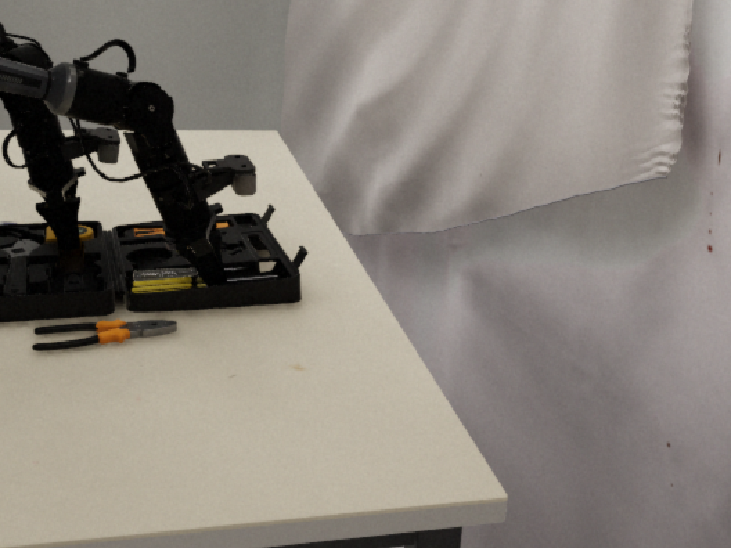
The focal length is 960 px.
The black toolbox near 50,291 lies at a distance from point 435,18 of about 88 centimetres.
Taking depth into account, the adjustable wrench near 18,251 and the pliers near 157,328 are 29 centimetres apart.
Judging by eye, the black toolbox near 50,291 is 114 centimetres from the camera.
In this image, the depth of point 10,242 is roughly 124 centimetres.
Point 71,93 lies at roughly 100 centimetres from the camera.
Point 463,462 appears at a camera distance of 84 centimetres.
